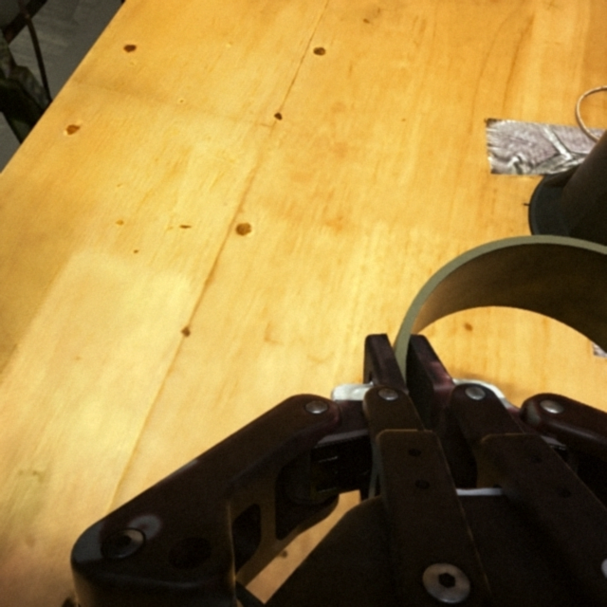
[request] Along the viewing direction, how far away is the point at [560, 26], in cm? No need to be exact.
[reply] Approximately 39cm
[request] Say the depth of the short open cylinder at [577, 297]. In cm, please. No need to be exact.
[reply] Approximately 19cm
[request] Identify the one closer to the camera: the point at [264, 126] or the point at [358, 465].
[reply] The point at [358, 465]
[request] Where along the depth axis is the point at [531, 367], counting from the camera, in cm? No need to be exact.
[reply] Approximately 27cm
[request] Range to the point at [390, 462], in cm? No need to be exact.
[reply] Approximately 9cm
[request] I want the one farther from the camera, the point at [367, 576] or the point at [355, 324].
[reply] The point at [355, 324]
[request] Straight-line distance, the point at [560, 26] to the short open cylinder at [577, 297], in cm? No need to be exact.
[reply] Approximately 31cm
[request] If I drew a straight line from the point at [390, 462] to the point at [367, 576], how long would it be, in cm? No need to be exact.
[reply] Approximately 2cm
